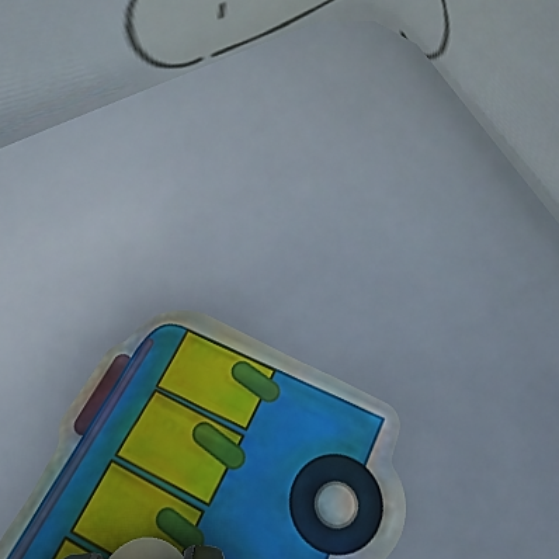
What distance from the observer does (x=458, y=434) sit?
6.93 inches

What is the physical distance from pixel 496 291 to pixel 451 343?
2.1 centimetres

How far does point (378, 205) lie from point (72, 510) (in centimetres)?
13.0

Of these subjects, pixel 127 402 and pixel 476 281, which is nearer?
pixel 127 402

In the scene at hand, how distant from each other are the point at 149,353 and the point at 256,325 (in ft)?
0.240

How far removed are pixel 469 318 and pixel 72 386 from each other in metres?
0.111

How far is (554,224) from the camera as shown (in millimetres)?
201

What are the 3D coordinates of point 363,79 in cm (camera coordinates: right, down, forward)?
(2.9, -6.8, 22.0)

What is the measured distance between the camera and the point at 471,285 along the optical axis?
0.192 metres

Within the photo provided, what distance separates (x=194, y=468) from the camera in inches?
4.18

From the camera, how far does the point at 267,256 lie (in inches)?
7.62

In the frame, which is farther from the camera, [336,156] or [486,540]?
[336,156]

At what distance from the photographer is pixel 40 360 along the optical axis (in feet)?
0.586

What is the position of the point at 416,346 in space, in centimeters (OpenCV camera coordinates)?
(3.7, 1.8, 18.5)

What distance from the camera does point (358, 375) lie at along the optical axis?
18.1 cm

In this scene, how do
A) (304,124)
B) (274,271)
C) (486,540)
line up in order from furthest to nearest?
(304,124), (274,271), (486,540)

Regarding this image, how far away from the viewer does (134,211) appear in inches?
7.78

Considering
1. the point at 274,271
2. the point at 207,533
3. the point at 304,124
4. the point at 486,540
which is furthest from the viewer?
the point at 304,124

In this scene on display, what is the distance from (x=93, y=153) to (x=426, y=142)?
0.352ft

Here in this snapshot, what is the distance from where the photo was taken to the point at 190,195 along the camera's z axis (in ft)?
0.657

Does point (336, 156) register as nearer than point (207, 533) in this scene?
No

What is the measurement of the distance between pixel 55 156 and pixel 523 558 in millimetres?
171

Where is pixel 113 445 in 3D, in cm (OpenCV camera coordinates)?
(-2.7, 2.7, 10.7)
